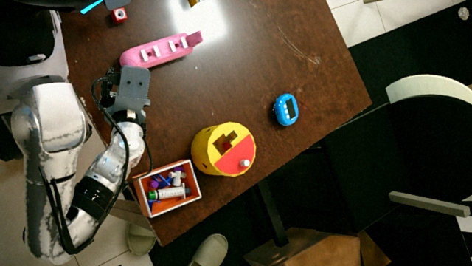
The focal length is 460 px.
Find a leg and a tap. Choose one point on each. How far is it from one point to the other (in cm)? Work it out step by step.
Leg: at (147, 52), depth ≈ 98.3 cm
Tap: at (177, 177), depth ≈ 100.8 cm
Gap in the image plane ≈ 28.0 cm
Depth gap = 100.8 − 98.3 = 2.5 cm
Distance = √(gap in the image plane² + depth gap²) = √(28.0² + 2.5²) = 28.1 cm
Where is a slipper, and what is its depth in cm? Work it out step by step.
Location: (219, 247)
Opposite edges: (199, 246), (222, 261)
Size in pixels = √((222 − 199)² + (261 − 246)²) = 27 px
Actual size ≈ 11.2 cm
Distance = focal length × actual size ÷ size in pixels = 460 × 11.2 ÷ 27 = 190.8 cm
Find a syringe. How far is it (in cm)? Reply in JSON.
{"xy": [172, 191], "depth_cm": 99.9}
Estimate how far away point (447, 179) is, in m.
1.666
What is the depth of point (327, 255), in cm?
177.5
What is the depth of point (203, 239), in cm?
183.7
